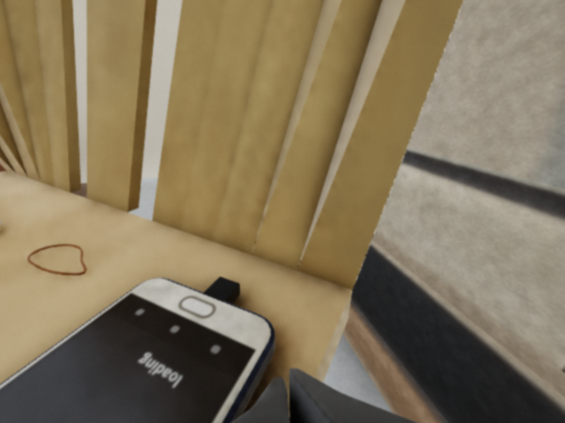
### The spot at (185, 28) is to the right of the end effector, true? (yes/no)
no

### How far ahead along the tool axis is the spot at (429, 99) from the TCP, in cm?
~28.3 centimeters

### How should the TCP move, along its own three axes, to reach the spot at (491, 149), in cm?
right by 24.9 centimeters, then up by 12.8 centimeters, then forward by 21.6 centimeters

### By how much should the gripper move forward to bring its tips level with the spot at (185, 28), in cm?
~9.4 centimeters

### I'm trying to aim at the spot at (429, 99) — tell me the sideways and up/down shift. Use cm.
right by 22.3 centimeters, then up by 21.4 centimeters

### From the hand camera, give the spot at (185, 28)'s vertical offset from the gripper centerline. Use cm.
up by 18.5 centimeters

